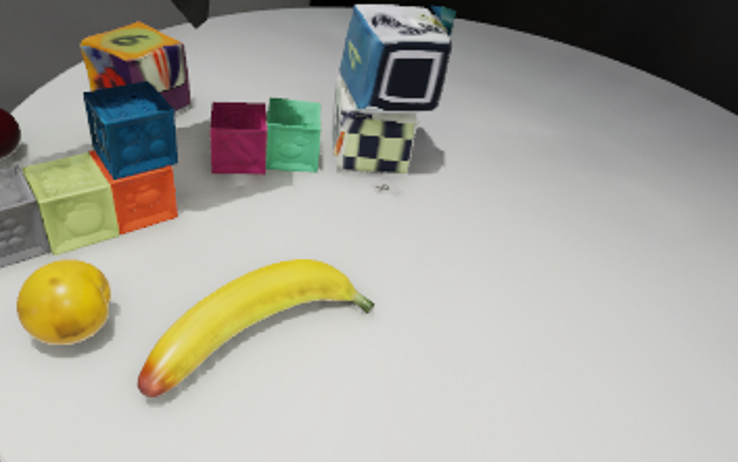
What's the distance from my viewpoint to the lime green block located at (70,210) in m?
0.445 m.
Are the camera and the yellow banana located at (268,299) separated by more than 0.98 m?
No.
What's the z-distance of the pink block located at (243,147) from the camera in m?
0.562 m.
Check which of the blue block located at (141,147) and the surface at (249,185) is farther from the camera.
The surface at (249,185).
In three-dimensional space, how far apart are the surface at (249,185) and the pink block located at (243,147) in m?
0.038 m.
